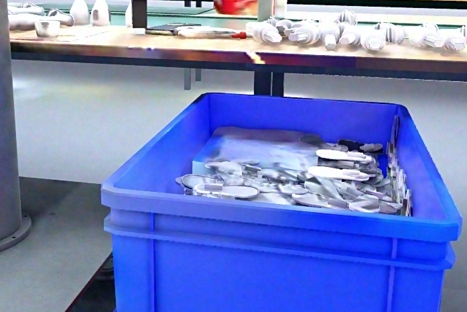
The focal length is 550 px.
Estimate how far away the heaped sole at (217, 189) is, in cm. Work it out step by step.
Actual span ≈ 9.1 cm
Edge pixels: (194, 188), (259, 192)
Span in pixels = √((259 − 194)² + (192 − 188)²) = 65 px
Depth = focal length × actual span ÷ span in pixels = 550 × 9.1 ÷ 65 = 77.0 cm
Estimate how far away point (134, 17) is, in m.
1.148
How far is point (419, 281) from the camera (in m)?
0.571
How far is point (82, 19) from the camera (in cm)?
135.0
